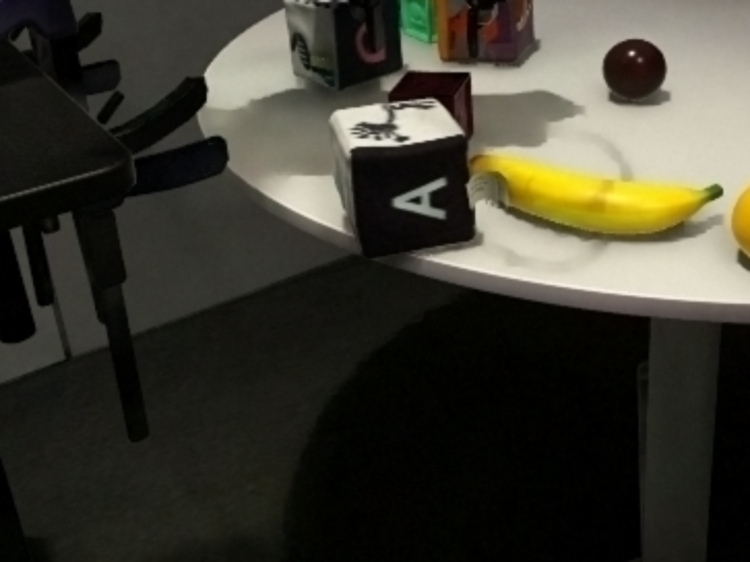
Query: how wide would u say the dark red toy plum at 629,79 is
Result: 5.3cm
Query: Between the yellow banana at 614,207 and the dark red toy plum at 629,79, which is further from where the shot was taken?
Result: the dark red toy plum
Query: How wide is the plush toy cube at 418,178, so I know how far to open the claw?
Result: 8.9cm
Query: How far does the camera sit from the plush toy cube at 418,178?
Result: 65.5cm
